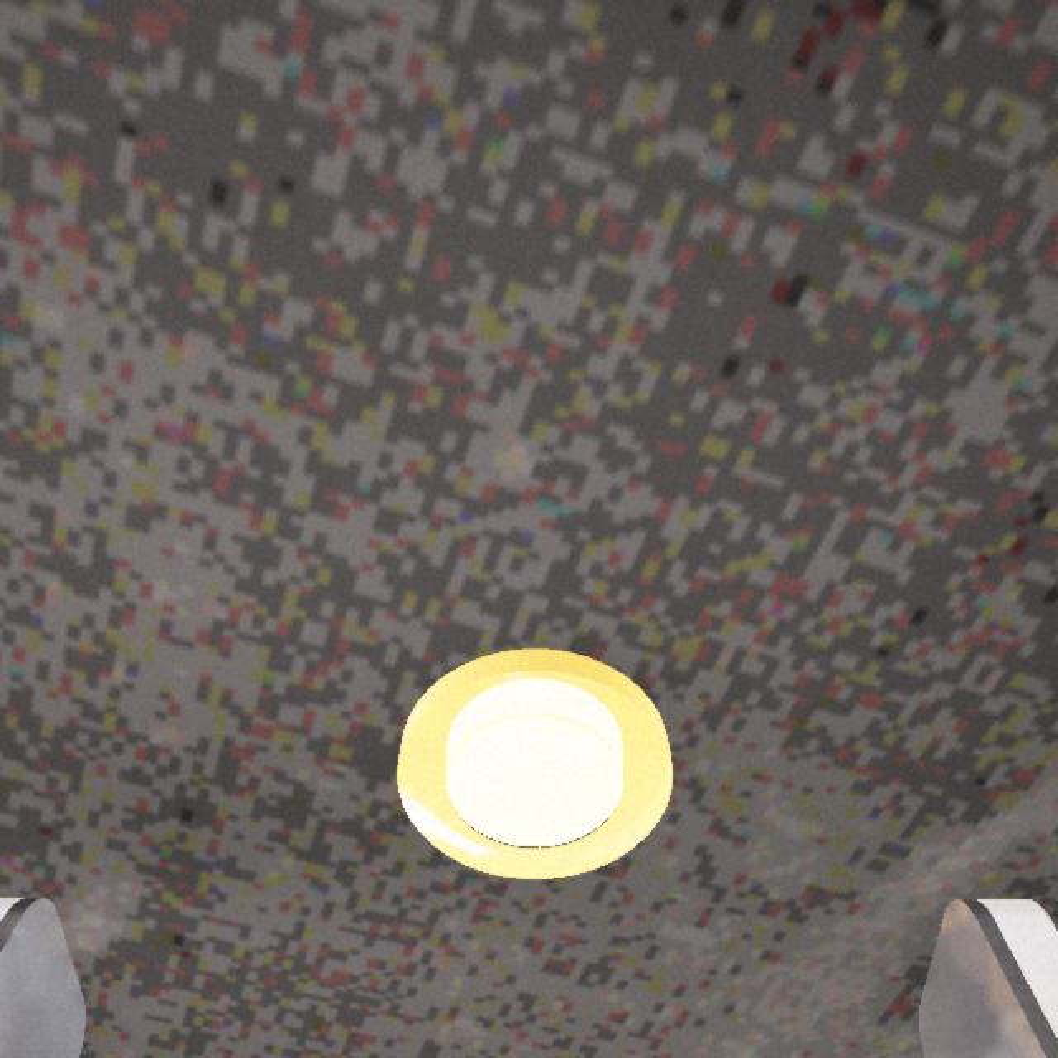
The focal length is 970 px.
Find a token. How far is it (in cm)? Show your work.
Position in the image: (533, 757)
Edge pixels: (398, 764), (670, 764)
Apparent size = 670 - 398 = 272 px
Real size ~ 2.8 cm
Distance from the camera = focal length * real size / apparent size = 970 * 2.8 / 272 = 10.0 cm
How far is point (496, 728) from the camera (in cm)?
9.6
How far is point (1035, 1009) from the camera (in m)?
0.079
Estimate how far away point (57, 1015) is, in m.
0.093
